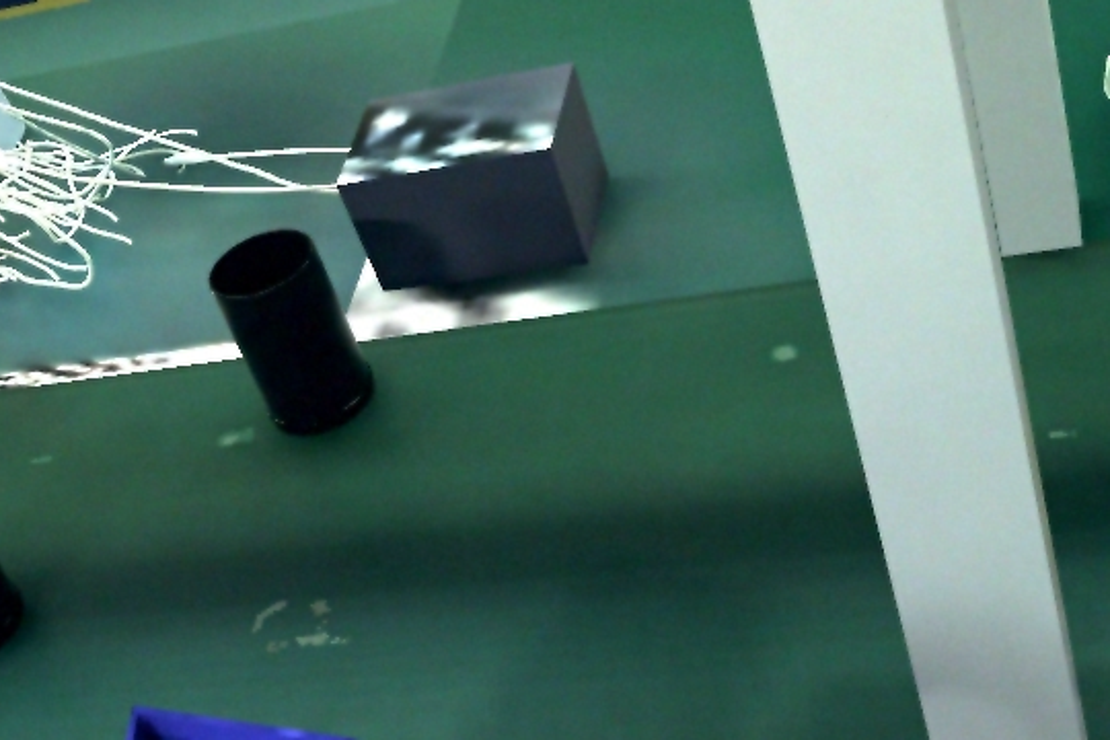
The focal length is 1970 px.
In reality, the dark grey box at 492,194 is 6 in wide.
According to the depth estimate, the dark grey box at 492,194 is 44 in from the camera.
